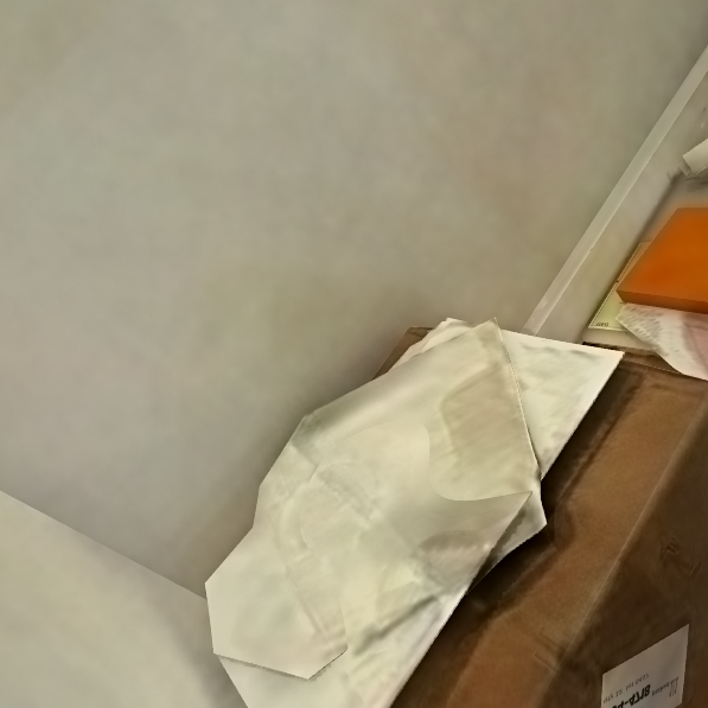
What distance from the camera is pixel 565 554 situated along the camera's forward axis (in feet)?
0.75

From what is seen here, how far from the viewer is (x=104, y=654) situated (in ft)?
0.72

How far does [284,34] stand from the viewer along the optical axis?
0.35m

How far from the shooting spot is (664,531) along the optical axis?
0.22 m

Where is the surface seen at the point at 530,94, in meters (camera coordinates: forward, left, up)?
(0.468, -0.142, 0.213)

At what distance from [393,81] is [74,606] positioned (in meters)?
0.37

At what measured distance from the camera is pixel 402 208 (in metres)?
0.42

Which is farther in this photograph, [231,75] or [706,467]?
[231,75]

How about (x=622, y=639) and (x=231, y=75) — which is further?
(x=231, y=75)

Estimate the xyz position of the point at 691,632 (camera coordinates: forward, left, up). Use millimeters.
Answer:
(244, -140, -116)

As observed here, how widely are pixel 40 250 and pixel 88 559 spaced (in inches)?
6.51

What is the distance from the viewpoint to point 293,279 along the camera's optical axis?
380 millimetres

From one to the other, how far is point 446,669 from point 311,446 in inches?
5.96

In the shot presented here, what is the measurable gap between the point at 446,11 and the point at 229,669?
439 mm

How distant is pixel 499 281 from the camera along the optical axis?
0.48m

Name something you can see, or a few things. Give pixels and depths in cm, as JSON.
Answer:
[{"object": "crumpled envelope", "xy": [292, 601], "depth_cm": 26.5}, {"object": "white paper", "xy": [396, 600], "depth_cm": 23.5}]

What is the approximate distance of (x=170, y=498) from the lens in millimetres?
357
